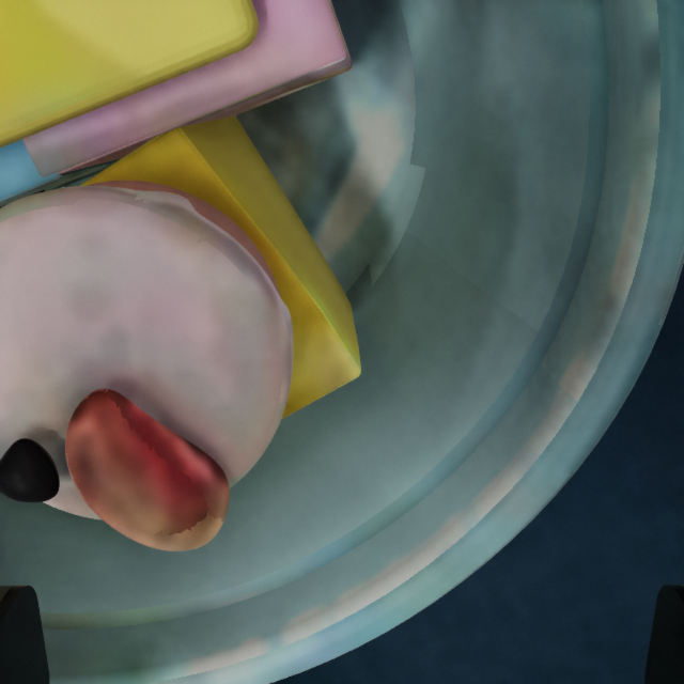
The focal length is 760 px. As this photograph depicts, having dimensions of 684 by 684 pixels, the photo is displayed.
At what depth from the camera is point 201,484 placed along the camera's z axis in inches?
5.46

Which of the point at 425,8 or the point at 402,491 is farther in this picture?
the point at 425,8

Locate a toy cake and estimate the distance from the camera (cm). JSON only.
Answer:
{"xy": [131, 438], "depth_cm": 13.2}

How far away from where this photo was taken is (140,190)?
14.3 centimetres

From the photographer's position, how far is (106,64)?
0.458ft

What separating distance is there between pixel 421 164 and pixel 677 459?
0.435 ft

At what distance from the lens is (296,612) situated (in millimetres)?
165

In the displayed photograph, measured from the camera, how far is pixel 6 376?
14.0 centimetres

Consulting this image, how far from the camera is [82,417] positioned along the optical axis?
0.429 feet

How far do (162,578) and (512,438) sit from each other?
0.300 feet

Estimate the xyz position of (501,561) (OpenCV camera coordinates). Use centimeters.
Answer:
(5.6, 7.7, 26.7)

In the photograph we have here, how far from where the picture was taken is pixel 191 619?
0.577ft

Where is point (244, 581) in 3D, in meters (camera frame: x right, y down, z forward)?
(-0.023, 0.056, 0.177)

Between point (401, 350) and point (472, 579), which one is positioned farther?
point (472, 579)

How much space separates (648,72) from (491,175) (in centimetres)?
5.5

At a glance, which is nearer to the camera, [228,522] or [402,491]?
[402,491]

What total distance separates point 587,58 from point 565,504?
163mm

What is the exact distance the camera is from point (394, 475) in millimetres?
175
